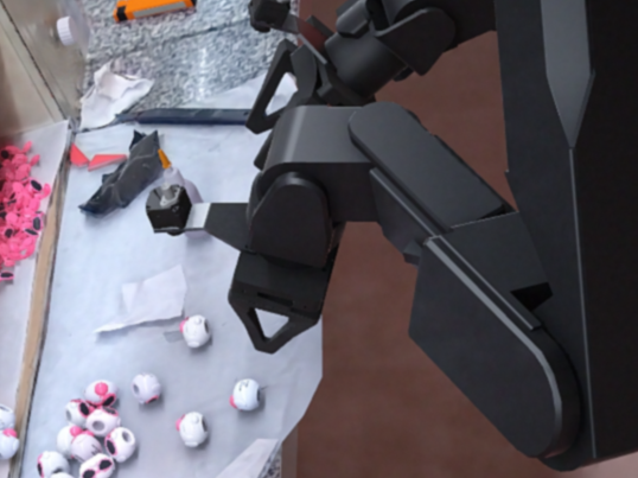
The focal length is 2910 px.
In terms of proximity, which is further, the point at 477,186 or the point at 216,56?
the point at 216,56

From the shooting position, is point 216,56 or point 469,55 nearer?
point 216,56

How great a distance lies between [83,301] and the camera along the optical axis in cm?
238.8

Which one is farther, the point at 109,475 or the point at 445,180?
the point at 109,475

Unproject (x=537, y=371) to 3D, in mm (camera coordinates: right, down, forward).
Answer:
(134, 81, 1784)

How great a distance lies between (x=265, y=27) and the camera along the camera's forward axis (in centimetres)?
226.4

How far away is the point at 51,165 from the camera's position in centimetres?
251.8

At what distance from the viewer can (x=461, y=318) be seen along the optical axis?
1.85m

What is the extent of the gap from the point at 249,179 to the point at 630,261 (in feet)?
2.31

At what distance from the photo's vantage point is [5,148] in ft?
8.30

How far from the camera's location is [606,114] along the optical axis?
1750 millimetres

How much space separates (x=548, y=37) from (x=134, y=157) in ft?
2.61

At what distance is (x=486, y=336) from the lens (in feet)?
5.99

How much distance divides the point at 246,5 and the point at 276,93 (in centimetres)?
15.9

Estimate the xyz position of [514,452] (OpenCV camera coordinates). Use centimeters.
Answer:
(20.9, 22.8, 311.8)

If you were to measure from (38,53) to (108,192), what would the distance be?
15.3 cm

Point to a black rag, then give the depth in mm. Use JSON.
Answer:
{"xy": [109, 196], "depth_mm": 2462}

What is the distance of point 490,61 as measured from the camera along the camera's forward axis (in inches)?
142.88
